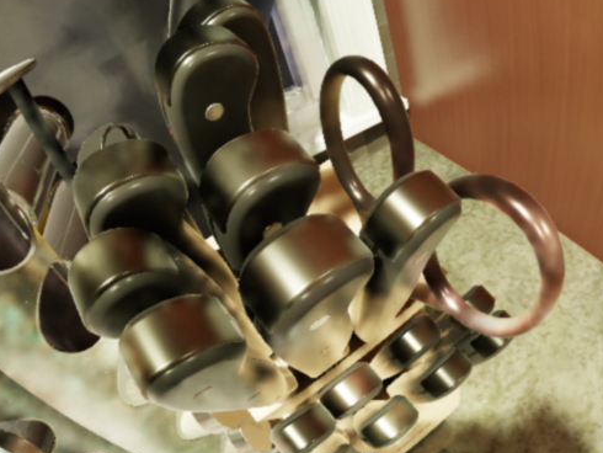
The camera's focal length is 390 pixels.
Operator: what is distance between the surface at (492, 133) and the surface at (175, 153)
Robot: 36.1 cm.
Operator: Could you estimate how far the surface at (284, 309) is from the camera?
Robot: 6.3 cm.
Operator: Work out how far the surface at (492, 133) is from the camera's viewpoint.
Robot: 40.2 cm.
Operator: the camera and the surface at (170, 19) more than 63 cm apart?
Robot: No.
